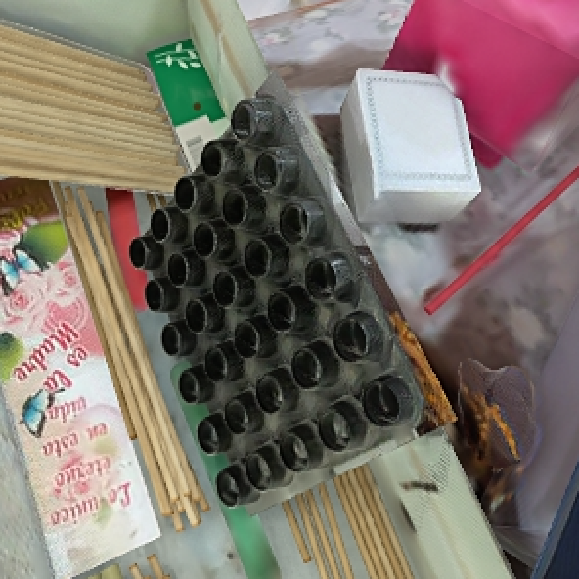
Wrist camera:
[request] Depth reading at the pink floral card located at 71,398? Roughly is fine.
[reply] 25 centimetres.
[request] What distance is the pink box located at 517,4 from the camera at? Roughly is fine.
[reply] Somewhere near 22 centimetres.
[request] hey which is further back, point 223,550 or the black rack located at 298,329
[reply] Probably point 223,550.
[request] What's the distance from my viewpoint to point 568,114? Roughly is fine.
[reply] Maybe 24 centimetres.
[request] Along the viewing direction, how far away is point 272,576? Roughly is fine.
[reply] 24 centimetres, roughly.
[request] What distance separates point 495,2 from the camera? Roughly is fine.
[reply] Close to 22 centimetres.
